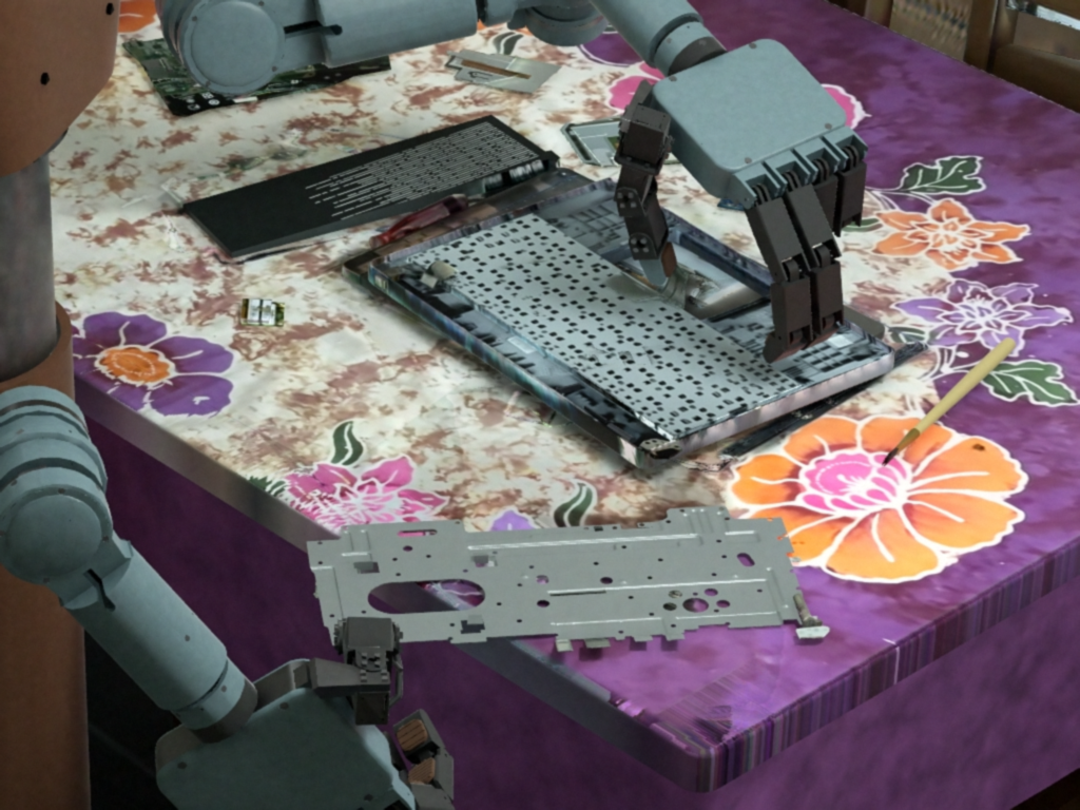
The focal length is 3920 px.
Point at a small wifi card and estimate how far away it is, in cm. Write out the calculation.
Location: (261, 314)
Endpoints: (241, 311), (283, 313)
Span in pixels = sqrt((283 - 241)^2 + (313 - 311)^2) = 42 px
Real span ≈ 2.9 cm
Depth = focal length * real span / span in pixels = 3920 * 2.9 / 42 = 270.7 cm
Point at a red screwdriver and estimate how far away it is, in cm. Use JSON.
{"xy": [448, 205], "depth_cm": 278.6}
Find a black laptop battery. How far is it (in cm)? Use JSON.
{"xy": [327, 197], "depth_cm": 280.2}
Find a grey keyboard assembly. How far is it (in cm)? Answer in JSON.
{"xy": [611, 339], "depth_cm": 261.6}
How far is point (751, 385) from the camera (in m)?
2.570
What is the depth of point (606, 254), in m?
2.723
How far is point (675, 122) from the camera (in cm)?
254.0
